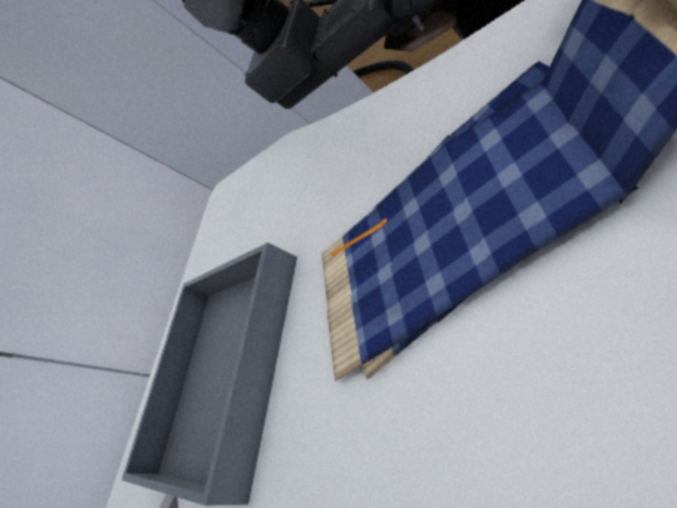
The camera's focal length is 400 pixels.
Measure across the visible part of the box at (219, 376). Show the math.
Real size ≈ 24.8 cm
Endpoints: (182, 498), (259, 246)
Size in the image = √((259 - 182)² + (498 - 246)²) = 264 px
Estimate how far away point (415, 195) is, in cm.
33.1
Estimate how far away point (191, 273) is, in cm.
66.1
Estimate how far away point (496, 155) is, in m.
0.283
